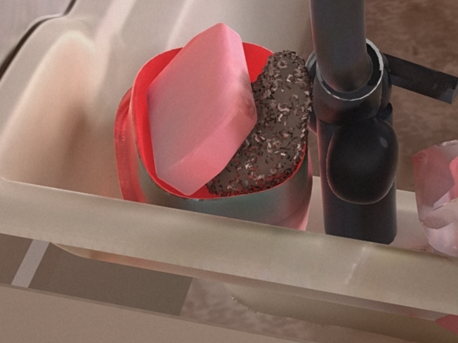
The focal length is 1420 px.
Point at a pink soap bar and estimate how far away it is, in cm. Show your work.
Pixel: (184, 100)
Edges: (154, 162), (245, 61)
Size in pixels = √((245 − 154)² + (162 − 61)²) = 136 px
Physical size ≈ 6.8 cm
Distance = focal length × physical size ÷ size in pixels = 1420 × 6.8 ÷ 136 = 71.0 cm
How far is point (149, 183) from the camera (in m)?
0.690
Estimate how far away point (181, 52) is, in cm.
73.2
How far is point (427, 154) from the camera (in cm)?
67.3
